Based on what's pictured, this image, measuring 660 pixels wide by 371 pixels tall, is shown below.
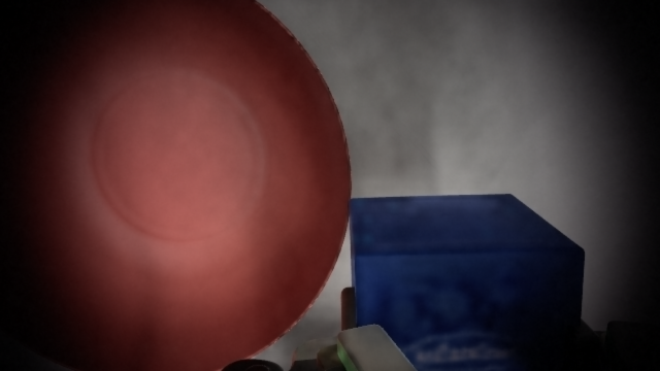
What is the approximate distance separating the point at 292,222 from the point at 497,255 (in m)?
0.153

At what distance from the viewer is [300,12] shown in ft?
0.877

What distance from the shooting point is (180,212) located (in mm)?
283

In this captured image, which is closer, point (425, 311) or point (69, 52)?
point (425, 311)

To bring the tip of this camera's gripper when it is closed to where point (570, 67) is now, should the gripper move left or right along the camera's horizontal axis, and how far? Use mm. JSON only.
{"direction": "right", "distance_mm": 84}

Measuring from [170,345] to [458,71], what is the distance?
0.619 ft

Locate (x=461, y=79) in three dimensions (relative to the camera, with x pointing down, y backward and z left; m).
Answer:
(-0.052, -0.273, -0.065)

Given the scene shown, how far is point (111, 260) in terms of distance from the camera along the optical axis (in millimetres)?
280

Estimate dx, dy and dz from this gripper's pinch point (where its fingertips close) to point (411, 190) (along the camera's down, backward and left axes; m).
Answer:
(-0.035, -0.116, -0.008)

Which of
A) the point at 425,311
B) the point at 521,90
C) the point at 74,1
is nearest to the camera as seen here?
the point at 425,311

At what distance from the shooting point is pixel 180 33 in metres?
0.257

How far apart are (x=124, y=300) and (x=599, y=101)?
0.834 ft

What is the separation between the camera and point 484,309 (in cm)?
13.4

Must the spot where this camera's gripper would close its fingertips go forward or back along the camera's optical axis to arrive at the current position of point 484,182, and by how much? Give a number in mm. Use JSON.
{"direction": "forward", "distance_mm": 114}

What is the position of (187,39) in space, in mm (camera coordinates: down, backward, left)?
(-68, -259, 67)

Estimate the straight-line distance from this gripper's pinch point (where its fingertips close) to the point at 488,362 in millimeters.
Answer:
32

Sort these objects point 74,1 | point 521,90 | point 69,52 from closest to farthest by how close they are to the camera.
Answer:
point 74,1
point 69,52
point 521,90

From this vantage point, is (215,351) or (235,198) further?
(235,198)

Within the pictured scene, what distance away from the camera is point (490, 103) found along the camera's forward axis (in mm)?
275

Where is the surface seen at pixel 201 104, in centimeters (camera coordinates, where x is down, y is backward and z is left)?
(-4.0, -27.1, 6.3)

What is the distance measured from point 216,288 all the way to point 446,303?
16.9 centimetres

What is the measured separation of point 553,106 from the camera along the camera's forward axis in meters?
0.275

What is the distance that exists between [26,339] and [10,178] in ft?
0.248

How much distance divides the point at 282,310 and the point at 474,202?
109mm

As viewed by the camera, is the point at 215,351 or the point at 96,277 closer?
the point at 215,351

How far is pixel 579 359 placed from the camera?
12.8 centimetres

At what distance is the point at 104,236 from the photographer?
28.2cm
